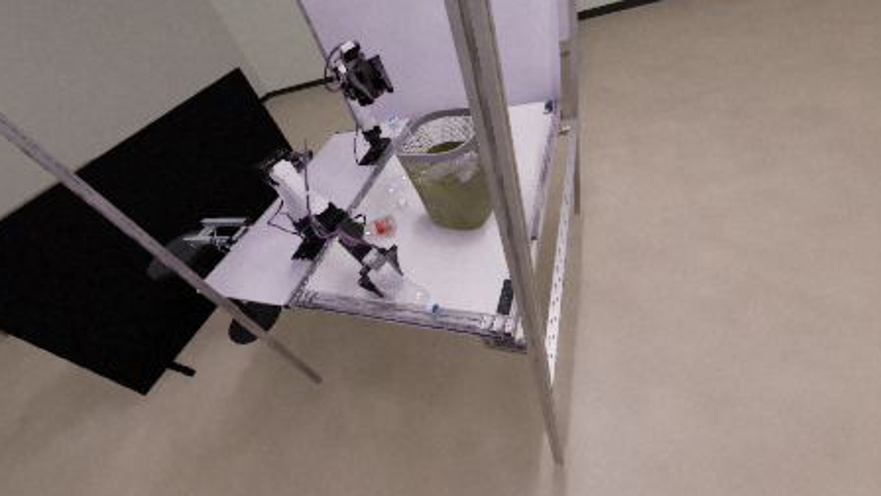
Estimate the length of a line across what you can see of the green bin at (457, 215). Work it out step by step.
Actual size ≈ 38.6 cm
Edge pixels: (427, 112), (455, 229)
Size in the image = √((455 - 427)² + (229 - 112)²) = 120 px
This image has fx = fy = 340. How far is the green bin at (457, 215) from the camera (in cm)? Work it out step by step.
Depth = focal length × actual size / size in the image = 340 × 38.6 / 120 = 109.4 cm
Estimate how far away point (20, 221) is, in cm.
157.3
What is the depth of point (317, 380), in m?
1.738
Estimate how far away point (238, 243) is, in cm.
151.7
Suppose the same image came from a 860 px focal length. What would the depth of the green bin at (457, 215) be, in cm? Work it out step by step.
Depth = focal length × actual size / size in the image = 860 × 38.6 / 120 = 276.6 cm
